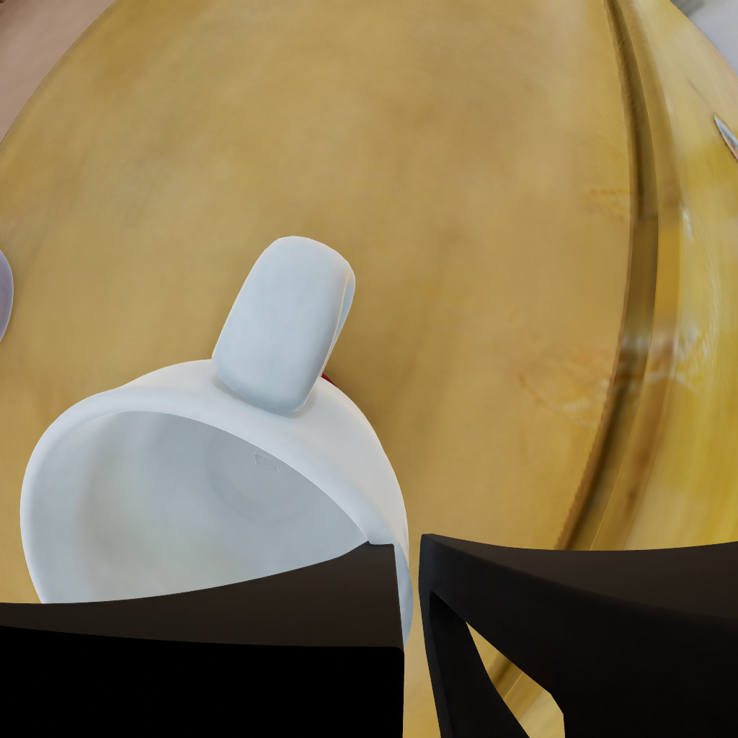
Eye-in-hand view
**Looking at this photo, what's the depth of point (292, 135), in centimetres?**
about 15.8 centimetres

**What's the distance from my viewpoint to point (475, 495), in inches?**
about 7.0 inches

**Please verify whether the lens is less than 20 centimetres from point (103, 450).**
yes

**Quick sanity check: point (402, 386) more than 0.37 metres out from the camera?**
no

